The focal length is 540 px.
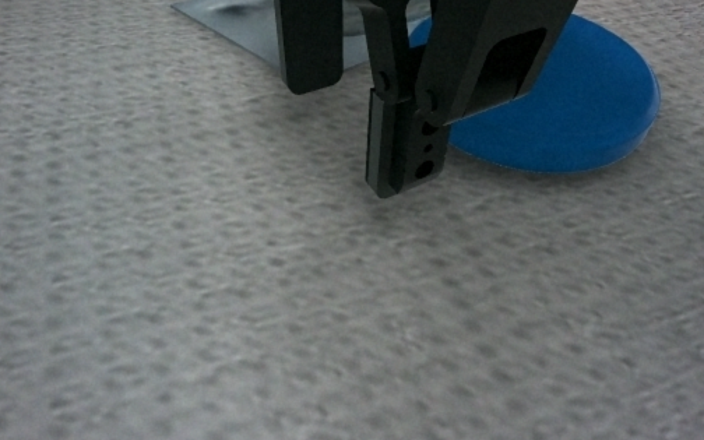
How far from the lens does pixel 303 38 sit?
0.599 ft

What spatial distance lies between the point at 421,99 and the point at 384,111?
0.024m

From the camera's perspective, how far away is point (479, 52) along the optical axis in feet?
0.317

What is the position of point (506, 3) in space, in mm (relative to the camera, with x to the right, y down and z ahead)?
(26, -37, 89)

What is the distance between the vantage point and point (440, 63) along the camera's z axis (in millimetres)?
105

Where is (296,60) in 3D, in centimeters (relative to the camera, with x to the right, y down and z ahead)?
(-1.9, -5.6, 18.7)

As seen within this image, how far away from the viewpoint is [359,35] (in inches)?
9.60

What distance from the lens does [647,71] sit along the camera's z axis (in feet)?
0.682

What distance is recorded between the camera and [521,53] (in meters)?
0.111

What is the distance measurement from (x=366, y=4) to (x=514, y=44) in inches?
1.31

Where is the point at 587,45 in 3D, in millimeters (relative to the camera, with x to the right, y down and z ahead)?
(99, -74, 219)

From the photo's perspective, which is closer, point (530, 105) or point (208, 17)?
point (530, 105)

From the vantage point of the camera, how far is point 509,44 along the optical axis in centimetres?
11.3

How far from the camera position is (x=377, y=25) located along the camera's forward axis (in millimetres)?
121

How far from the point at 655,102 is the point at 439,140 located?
0.107m

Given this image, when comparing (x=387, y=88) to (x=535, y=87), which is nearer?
(x=387, y=88)

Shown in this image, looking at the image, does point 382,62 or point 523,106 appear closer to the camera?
point 382,62

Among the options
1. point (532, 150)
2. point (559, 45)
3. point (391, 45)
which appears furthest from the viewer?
point (559, 45)

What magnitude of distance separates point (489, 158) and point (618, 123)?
0.155 ft

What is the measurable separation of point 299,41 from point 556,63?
4.06 inches

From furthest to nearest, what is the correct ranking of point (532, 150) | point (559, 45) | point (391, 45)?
point (559, 45) > point (532, 150) > point (391, 45)

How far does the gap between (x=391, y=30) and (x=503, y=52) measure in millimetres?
25

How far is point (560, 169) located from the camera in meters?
0.187
